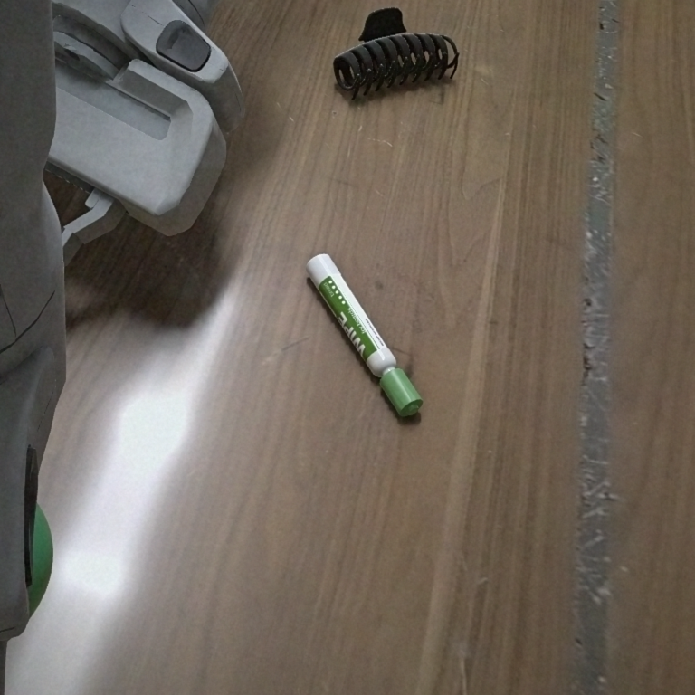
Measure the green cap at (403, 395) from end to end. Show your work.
Physical size ≈ 3.0 cm
Edge pixels: (387, 372), (415, 413)
Size in the image = √((415 - 387)² + (413 - 372)²) = 50 px
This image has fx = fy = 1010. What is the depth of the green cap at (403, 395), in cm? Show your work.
Depth = focal length · physical size / size in the image = 1010 · 3.0 / 50 = 60.6 cm
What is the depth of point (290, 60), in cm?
81.2
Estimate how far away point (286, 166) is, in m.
0.732
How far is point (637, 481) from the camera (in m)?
0.616
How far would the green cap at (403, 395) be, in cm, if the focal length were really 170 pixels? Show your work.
Depth = focal length · physical size / size in the image = 170 · 3.0 / 50 = 10.2 cm
